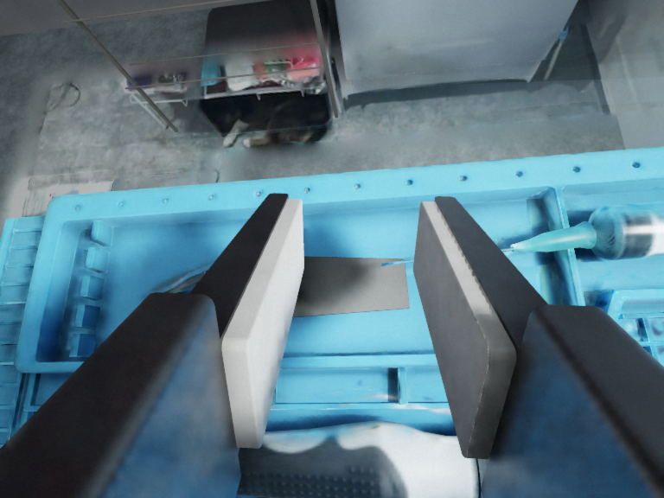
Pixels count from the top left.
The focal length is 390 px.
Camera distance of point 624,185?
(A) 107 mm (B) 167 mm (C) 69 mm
(A) 107 mm
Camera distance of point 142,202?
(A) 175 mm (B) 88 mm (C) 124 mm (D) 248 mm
(C) 124 mm
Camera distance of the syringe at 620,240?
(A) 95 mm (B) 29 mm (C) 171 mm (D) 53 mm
(A) 95 mm
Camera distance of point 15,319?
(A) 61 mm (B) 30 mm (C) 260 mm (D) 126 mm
(D) 126 mm
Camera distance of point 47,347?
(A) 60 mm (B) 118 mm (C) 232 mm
(B) 118 mm
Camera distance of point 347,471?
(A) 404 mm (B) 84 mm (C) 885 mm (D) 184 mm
(B) 84 mm
